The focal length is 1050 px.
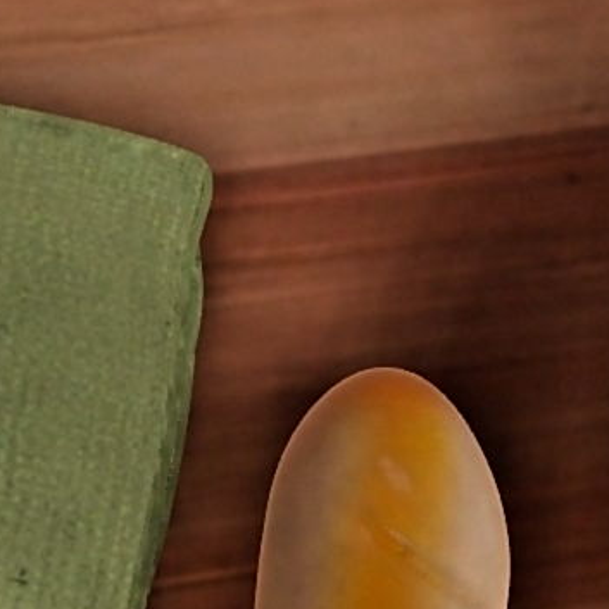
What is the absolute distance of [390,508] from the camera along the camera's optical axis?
0.10m

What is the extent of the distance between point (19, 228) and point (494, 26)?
6.3cm

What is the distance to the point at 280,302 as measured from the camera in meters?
0.13

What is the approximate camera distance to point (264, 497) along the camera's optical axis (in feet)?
0.43

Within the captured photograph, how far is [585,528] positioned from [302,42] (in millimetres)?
71

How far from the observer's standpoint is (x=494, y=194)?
133 millimetres

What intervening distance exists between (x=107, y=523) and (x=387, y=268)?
4.6cm

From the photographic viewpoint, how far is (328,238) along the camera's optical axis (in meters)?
0.13

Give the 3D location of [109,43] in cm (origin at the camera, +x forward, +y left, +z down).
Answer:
(13.2, 2.4, -3.2)

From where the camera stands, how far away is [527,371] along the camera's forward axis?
0.434ft

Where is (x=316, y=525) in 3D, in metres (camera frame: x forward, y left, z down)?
(0.106, -0.001, 0.022)

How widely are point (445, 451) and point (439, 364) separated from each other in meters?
0.03

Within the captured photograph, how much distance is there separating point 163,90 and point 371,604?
6.8 centimetres

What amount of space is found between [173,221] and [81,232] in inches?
0.41

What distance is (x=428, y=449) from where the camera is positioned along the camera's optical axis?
0.11 meters

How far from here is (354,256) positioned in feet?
0.43

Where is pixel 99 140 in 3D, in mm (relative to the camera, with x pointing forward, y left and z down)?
(123, 23, -19)

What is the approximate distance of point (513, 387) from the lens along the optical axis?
5.20 inches
